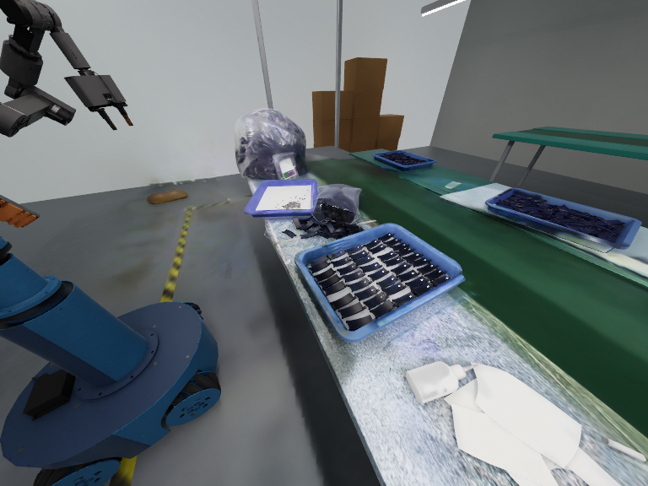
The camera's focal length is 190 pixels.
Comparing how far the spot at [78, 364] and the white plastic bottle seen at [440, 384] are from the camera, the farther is the spot at [78, 364].
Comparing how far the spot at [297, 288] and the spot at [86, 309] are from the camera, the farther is the spot at [86, 309].
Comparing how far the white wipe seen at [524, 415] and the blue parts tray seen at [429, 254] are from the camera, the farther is the blue parts tray.
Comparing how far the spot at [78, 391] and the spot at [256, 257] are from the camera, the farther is the spot at [256, 257].
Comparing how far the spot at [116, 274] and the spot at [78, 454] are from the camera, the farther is the spot at [116, 274].
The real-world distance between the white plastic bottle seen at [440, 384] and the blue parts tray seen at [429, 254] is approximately 31.7 cm.
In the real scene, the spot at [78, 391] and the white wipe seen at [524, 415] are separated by 123.8 cm, point to point.
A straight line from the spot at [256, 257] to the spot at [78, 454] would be 120.4 cm long.
